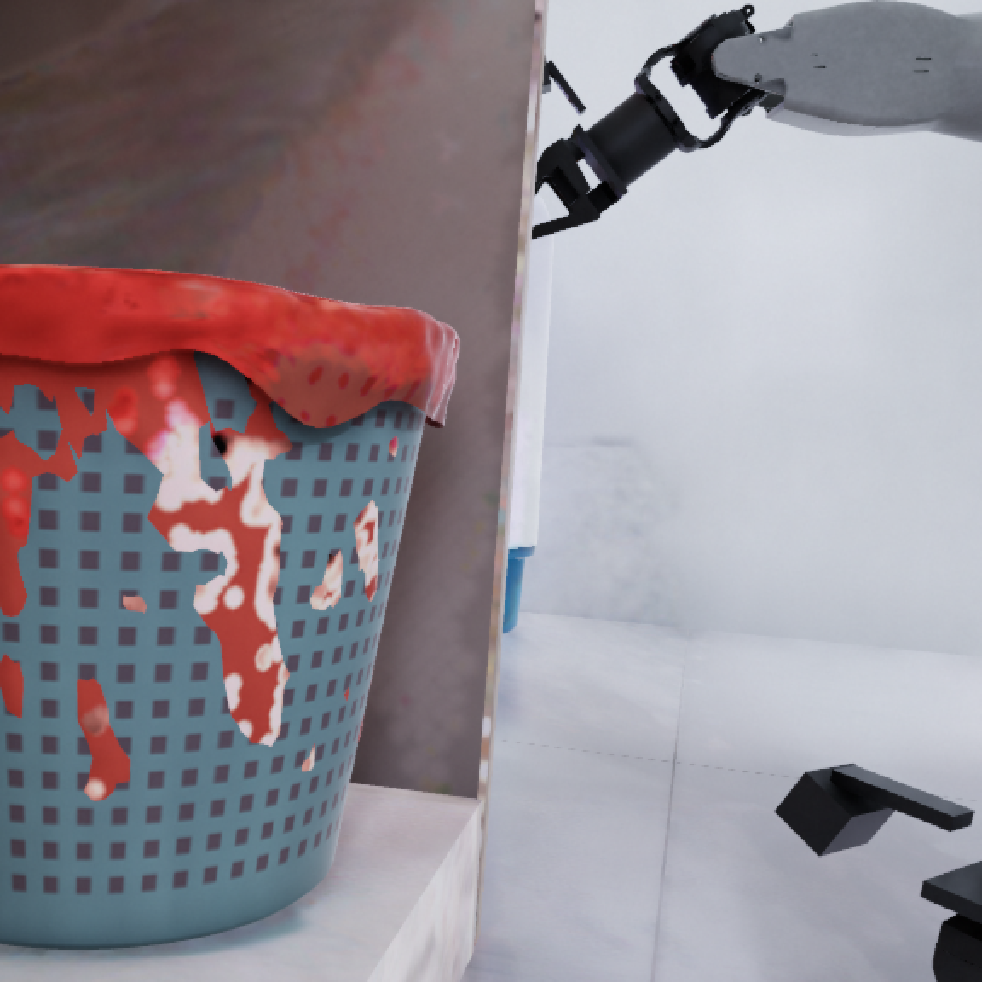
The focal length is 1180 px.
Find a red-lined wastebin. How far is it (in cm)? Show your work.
Pixel: (138, 461)
Edge pixels: (109, 268), (109, 949)
Size in the image = 949 − 268 = 681 px
Real size ≈ 23.9 cm
Distance = focal length × real size / size in the image = 1180 × 23.9 / 681 = 41.4 cm
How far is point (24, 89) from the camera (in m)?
0.678
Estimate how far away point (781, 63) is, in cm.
89.3
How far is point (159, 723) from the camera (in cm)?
40.8
